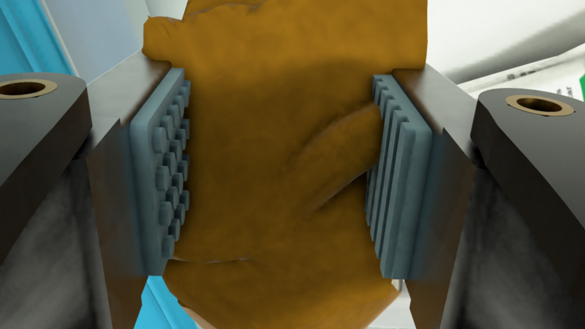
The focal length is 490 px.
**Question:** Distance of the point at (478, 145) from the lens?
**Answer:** About 1.9 inches

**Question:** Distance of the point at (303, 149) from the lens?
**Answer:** About 3.0 inches

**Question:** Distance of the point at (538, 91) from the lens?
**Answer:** About 2.0 inches

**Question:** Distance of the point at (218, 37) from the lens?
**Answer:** About 3.0 inches

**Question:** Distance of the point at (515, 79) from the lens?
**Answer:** About 10.9 inches

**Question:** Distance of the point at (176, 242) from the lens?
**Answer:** About 3.2 inches

